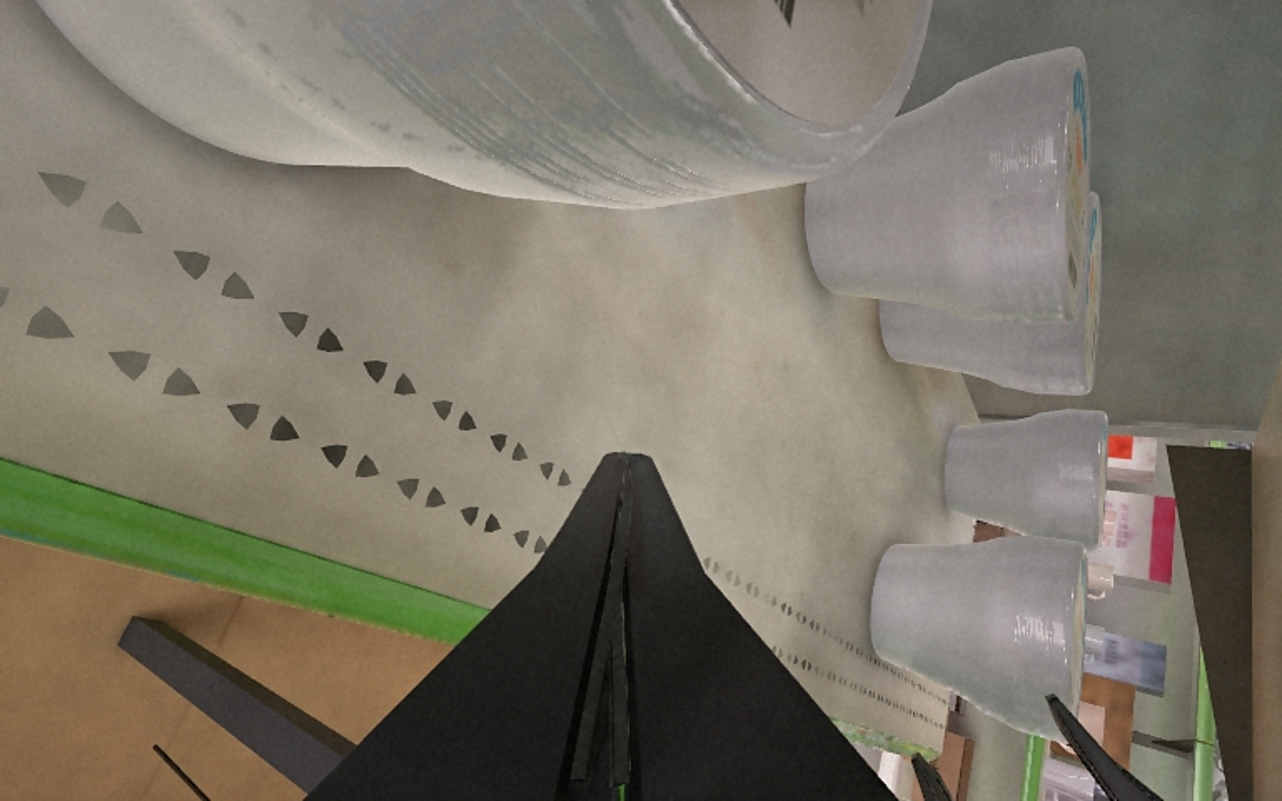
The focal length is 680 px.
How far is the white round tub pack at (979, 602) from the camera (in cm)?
48.9
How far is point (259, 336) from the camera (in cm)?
16.3
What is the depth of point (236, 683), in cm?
78.1
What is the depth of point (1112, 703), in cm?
156.6
